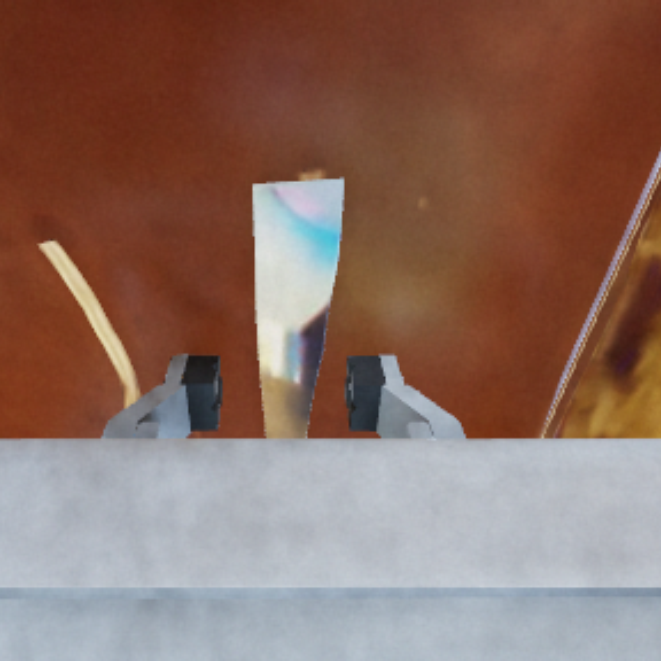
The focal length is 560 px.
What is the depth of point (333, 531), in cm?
10.6
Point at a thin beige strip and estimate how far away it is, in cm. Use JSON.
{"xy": [86, 297], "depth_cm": 16.7}
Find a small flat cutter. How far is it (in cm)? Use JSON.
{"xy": [292, 322], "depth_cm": 17.0}
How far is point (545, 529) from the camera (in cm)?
10.6
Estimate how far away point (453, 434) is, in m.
0.139
